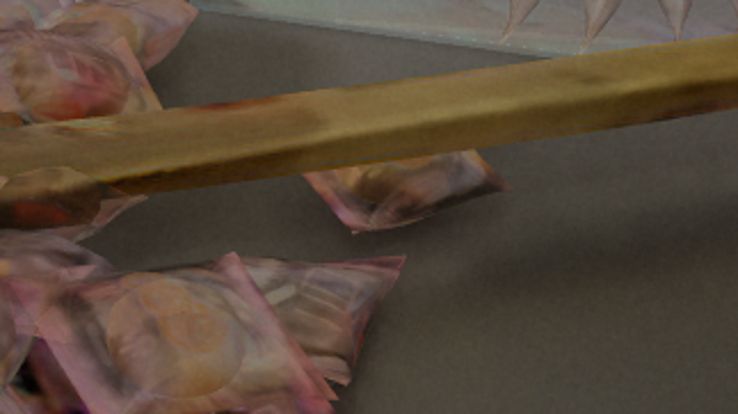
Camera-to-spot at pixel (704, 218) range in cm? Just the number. 94.7
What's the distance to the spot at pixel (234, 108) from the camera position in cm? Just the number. 86.6
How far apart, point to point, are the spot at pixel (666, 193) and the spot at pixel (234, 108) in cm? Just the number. 21.5
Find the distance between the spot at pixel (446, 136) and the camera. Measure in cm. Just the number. 89.0
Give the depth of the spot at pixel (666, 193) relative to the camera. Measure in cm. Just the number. 95.9
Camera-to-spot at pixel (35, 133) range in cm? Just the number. 83.9
